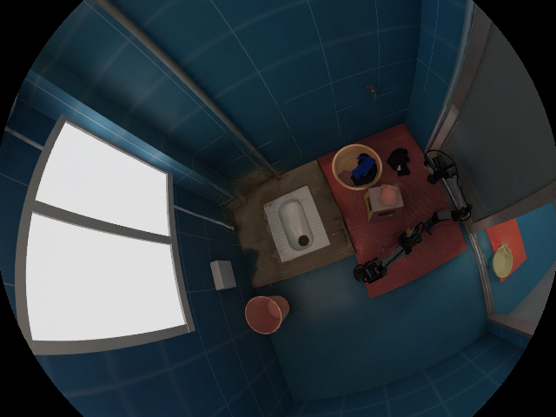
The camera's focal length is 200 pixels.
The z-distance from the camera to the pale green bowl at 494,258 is 0.77 m.
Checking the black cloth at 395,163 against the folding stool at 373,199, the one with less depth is the folding stool.
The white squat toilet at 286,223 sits 1.57 m from the camera.
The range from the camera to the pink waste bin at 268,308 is 1.40 m.
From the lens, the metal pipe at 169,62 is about 0.53 m away.
